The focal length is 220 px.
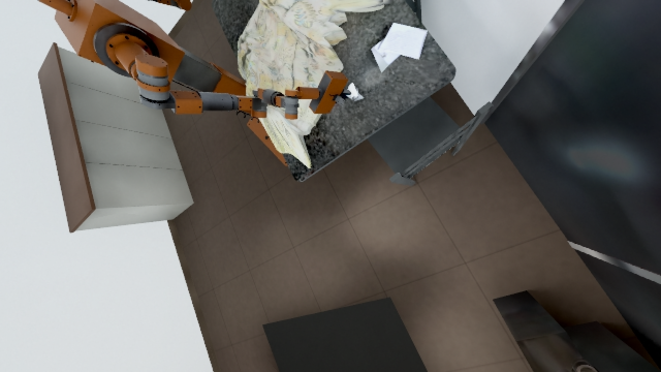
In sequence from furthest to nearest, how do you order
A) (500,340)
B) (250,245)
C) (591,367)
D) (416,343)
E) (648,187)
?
(250,245) → (416,343) → (500,340) → (591,367) → (648,187)

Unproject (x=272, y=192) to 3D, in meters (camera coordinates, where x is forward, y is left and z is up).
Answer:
(2.087, 0.554, -0.064)

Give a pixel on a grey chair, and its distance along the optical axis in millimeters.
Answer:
[417,130], 1131 millimeters

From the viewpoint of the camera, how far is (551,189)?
1091 millimetres

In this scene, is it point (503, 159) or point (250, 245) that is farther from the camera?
point (250, 245)

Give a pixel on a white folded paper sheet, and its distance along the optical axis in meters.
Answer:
(380, 55), 0.915 meters

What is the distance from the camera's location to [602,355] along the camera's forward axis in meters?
0.999

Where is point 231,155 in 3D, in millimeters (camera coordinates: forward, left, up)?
(2312, 1037, 320)

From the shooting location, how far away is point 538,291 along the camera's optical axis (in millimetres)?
1279

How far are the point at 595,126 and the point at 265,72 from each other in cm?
124.2

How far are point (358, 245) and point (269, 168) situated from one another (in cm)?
109.5

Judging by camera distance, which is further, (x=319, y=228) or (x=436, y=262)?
(x=319, y=228)

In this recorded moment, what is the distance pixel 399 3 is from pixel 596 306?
1821 millimetres

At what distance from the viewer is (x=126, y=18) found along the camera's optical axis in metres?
0.723

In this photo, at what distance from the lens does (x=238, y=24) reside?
4.117 ft

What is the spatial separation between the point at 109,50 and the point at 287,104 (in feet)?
1.888

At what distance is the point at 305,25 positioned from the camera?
0.981m

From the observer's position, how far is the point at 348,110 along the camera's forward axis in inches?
38.23

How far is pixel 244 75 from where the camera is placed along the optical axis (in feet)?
3.986
